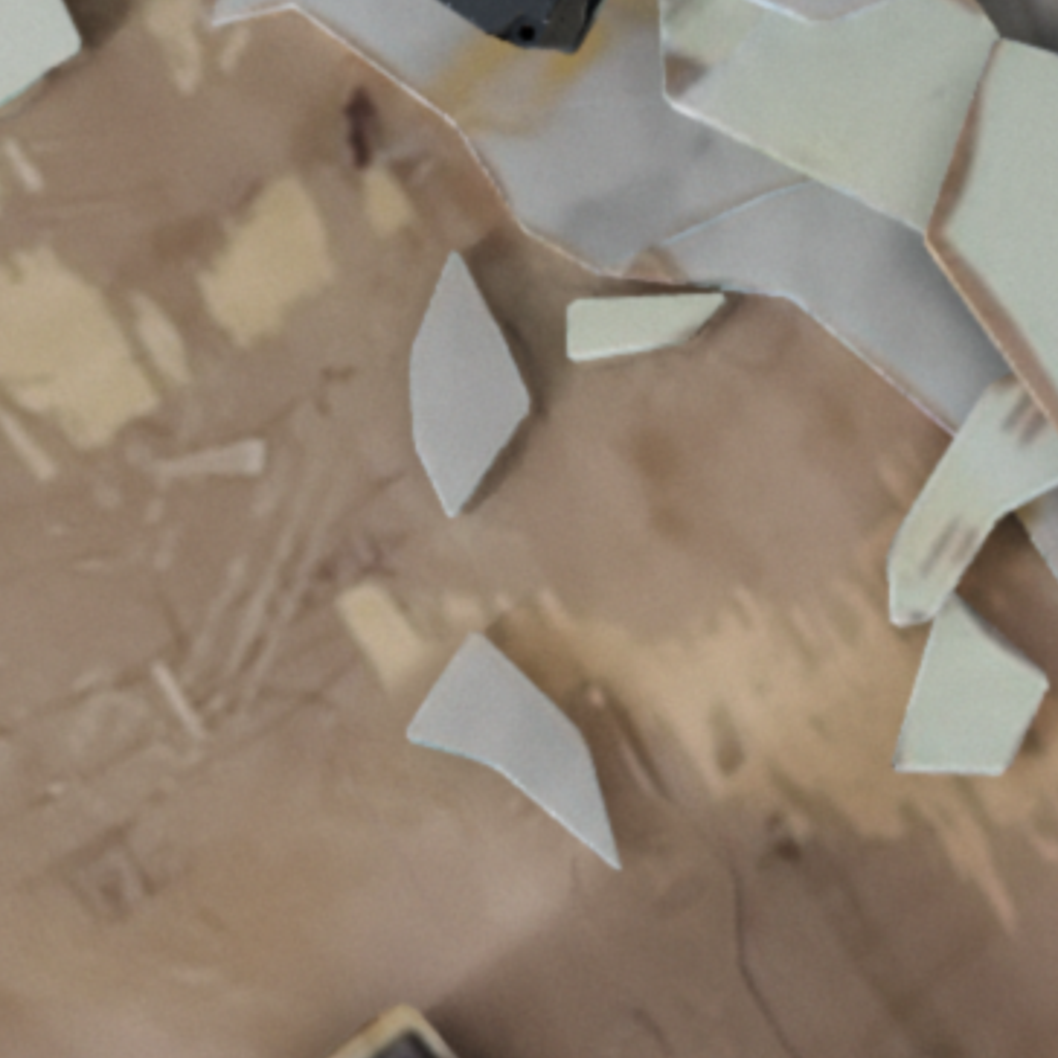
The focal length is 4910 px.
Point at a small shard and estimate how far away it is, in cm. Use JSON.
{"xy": [678, 312], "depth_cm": 73.1}
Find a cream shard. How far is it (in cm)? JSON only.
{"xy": [908, 103], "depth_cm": 73.4}
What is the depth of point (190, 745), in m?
0.723
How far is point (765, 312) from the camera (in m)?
0.733
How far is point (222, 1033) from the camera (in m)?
0.711
